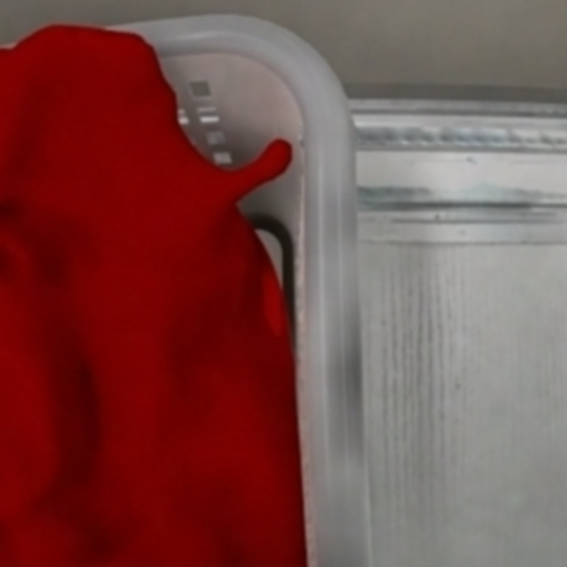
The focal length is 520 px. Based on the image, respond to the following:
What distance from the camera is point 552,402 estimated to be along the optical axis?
0.680ft

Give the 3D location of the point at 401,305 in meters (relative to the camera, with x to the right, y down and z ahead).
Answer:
(0.051, 0.010, 0.225)

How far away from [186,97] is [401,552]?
204 mm

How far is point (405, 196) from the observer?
0.800 feet

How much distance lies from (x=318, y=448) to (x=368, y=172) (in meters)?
0.17

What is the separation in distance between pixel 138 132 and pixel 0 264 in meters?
0.06

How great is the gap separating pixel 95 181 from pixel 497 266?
16.9 centimetres

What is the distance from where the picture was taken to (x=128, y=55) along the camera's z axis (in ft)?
0.43

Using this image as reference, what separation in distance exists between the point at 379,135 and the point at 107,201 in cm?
14.9

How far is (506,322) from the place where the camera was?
21.6cm

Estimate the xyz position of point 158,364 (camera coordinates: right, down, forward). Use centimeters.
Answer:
(-3.6, 2.4, 14.7)

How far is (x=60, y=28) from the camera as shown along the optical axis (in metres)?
0.13

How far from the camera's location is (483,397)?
0.21m

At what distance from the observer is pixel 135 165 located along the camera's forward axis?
0.484ft

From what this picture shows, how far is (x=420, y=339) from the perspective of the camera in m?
0.22

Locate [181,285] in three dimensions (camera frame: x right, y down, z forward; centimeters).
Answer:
(-3.0, 0.1, 15.2)

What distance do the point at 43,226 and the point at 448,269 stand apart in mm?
165

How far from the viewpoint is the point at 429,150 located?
0.25 metres
